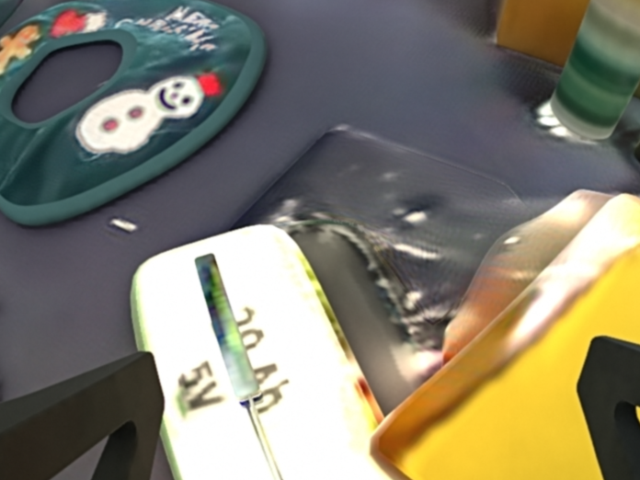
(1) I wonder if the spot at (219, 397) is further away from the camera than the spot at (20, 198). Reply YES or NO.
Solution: NO
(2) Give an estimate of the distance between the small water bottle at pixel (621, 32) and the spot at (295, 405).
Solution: 280 millimetres
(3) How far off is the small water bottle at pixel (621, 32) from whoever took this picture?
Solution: 216 millimetres
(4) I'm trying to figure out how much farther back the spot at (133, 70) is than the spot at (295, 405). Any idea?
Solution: 144 millimetres
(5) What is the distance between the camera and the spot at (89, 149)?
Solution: 255 millimetres
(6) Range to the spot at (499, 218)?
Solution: 237 millimetres
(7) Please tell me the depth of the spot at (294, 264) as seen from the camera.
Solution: 192 millimetres
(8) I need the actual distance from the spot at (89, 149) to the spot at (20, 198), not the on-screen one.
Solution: 54 millimetres
